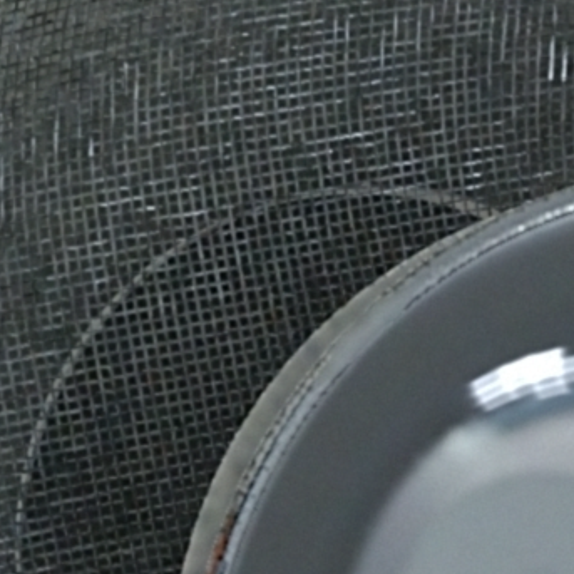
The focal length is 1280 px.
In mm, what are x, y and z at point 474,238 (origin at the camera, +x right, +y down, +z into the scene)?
(21, -5, 149)

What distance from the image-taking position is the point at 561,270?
18.4 centimetres

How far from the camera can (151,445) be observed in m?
0.195

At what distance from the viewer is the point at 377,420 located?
19.0cm

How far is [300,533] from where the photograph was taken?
0.611ft

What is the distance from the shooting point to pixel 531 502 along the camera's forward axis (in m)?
0.206

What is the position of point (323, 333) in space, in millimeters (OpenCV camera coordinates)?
(4, 6, 158)

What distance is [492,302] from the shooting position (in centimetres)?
18.5

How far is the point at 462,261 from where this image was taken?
0.488ft

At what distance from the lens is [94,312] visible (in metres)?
0.205

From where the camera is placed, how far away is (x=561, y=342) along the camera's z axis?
197 millimetres

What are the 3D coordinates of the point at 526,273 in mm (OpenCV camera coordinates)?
(33, -2, 182)
